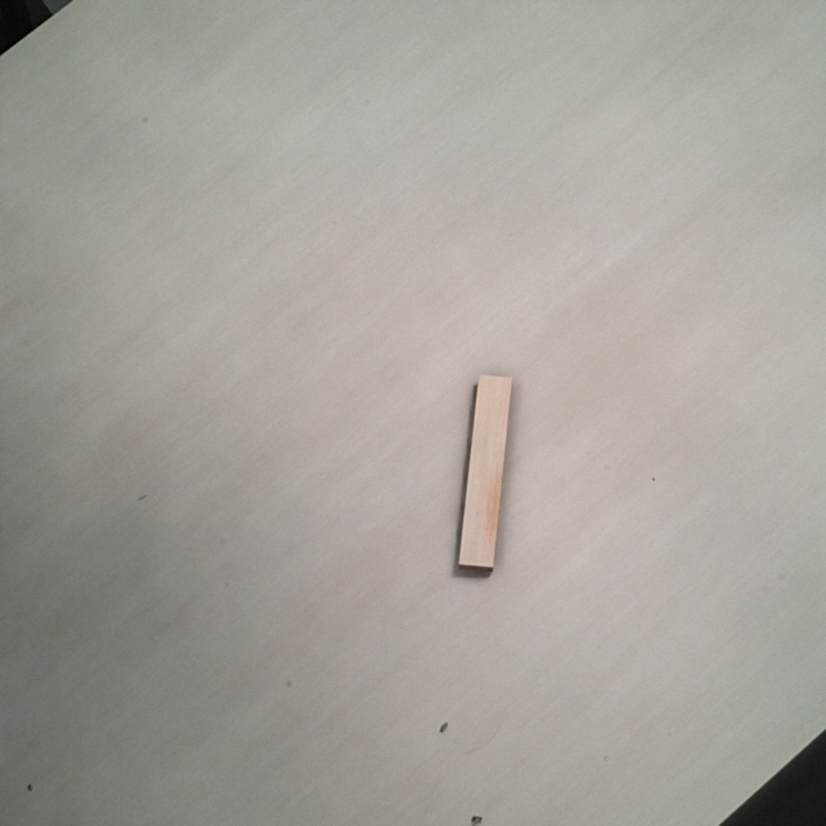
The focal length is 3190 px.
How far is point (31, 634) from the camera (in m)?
1.623
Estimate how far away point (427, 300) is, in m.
1.690
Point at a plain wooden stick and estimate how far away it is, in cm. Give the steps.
Pixel: (489, 447)
Edge pixels: (468, 471), (502, 475)
Size in pixels = √((502 − 468)² + (475 − 471)²) = 34 px
Real size ≈ 1.7 cm
Depth = focal length × real size ÷ size in pixels = 3190 × 1.7 ÷ 34 = 159.5 cm
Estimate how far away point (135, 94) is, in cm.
174.3
